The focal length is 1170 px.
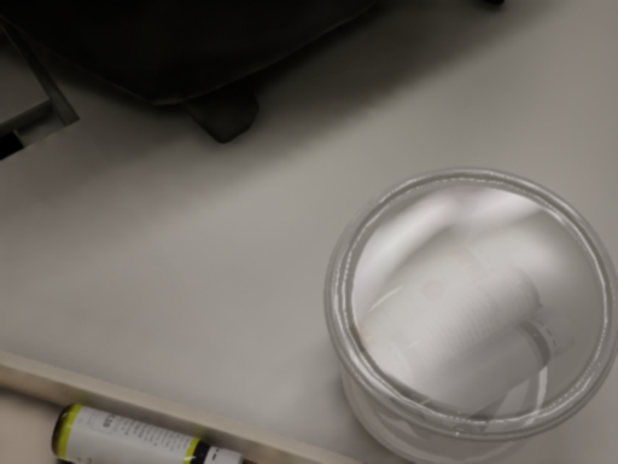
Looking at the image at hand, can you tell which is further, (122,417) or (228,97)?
(228,97)

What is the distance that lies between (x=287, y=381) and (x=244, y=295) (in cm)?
4.7

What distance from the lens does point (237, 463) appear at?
486 mm

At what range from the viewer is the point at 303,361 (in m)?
0.53

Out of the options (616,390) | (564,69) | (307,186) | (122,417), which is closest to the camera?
(122,417)

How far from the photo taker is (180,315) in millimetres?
543

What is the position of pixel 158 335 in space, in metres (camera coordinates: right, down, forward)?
(-0.069, 0.047, 0.538)

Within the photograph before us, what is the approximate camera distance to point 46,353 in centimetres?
53.2

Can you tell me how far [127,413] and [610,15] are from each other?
33.7 cm

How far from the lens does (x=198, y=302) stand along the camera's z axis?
546 millimetres

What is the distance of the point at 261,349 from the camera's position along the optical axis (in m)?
0.54

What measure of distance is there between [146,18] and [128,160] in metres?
0.07

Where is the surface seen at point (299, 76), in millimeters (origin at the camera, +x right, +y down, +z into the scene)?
(-5, -81, 609)

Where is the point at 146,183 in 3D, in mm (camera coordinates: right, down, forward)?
(-80, -24, 576)

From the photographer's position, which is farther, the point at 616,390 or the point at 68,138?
the point at 68,138

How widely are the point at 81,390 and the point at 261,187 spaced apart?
14.0 cm

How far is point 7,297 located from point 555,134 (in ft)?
0.93

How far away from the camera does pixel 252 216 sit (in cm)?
56.9

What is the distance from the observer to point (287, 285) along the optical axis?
0.55 meters

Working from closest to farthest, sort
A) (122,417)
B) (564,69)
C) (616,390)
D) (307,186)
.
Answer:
(122,417) < (616,390) < (307,186) < (564,69)

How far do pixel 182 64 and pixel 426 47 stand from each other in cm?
13.4

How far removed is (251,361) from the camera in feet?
1.75

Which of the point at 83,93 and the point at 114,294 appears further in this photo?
the point at 83,93
